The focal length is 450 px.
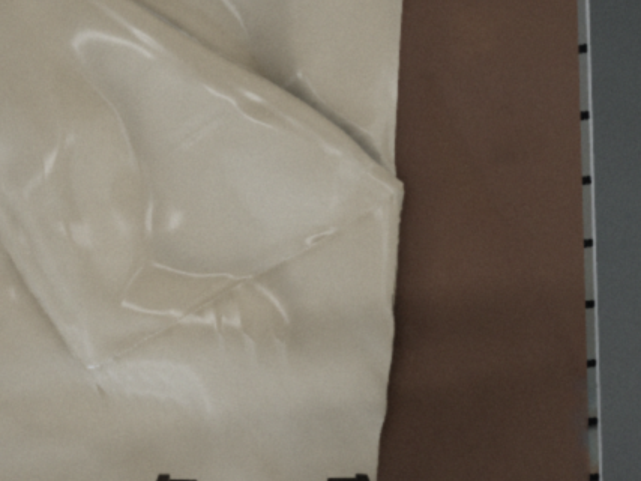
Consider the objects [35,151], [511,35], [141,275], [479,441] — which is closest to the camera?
[35,151]

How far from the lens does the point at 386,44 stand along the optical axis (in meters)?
0.28

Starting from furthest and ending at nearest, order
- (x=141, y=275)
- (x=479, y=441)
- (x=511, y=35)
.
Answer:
(x=479, y=441) > (x=511, y=35) > (x=141, y=275)

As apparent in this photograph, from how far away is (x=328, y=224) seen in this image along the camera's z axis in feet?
0.86

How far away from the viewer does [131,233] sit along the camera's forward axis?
0.26 m

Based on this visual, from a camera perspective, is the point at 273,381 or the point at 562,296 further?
the point at 562,296

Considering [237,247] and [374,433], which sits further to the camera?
[374,433]

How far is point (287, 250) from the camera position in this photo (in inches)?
10.50

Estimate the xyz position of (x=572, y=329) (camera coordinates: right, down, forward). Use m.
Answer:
(0.159, 0.058, 0.308)

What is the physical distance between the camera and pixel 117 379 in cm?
26.9

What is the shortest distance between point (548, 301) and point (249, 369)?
0.638 ft

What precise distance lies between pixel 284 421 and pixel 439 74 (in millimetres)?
236

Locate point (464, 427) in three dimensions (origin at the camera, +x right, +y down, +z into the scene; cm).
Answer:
(9.3, 12.3, 30.6)

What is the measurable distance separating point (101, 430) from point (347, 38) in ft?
0.95

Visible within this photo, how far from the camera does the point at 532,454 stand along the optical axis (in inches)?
12.34

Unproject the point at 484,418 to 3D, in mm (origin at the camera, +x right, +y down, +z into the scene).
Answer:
(105, 117, 307)

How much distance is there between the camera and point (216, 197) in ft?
0.85

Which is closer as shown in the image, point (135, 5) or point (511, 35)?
point (135, 5)

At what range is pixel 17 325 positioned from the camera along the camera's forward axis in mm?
253

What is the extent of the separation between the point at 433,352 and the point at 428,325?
0.72 inches

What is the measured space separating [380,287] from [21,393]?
0.24 meters

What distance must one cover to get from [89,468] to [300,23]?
12.15 inches

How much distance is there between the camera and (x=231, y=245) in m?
0.27
